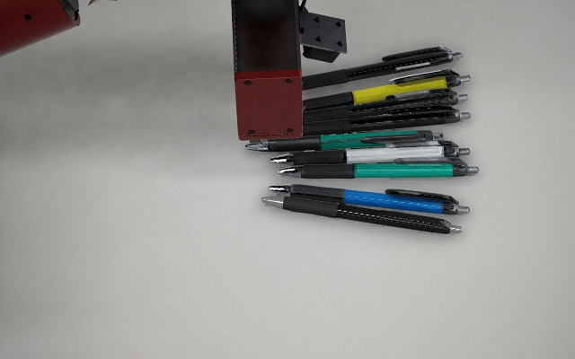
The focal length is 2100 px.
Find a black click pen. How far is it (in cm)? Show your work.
Location: (421, 223)
Endpoints: (283, 203), (461, 229)
Apparent span = √((461 - 283)² + (229 - 203)²) = 180 px
True span ≈ 12.8 cm
Distance = focal length × true span / apparent span = 2100 × 12.8 / 180 = 149.3 cm
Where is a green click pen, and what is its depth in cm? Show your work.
Location: (292, 143)
Endpoints: (245, 146), (443, 135)
Apparent span = √((443 - 245)² + (146 - 135)²) = 198 px
True span ≈ 14.4 cm
Distance = focal length × true span / apparent span = 2100 × 14.4 / 198 = 152.7 cm
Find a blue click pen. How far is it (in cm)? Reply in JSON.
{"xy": [438, 200], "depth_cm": 148.8}
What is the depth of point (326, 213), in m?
1.488
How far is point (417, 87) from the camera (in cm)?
154.9
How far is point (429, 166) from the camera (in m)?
1.506
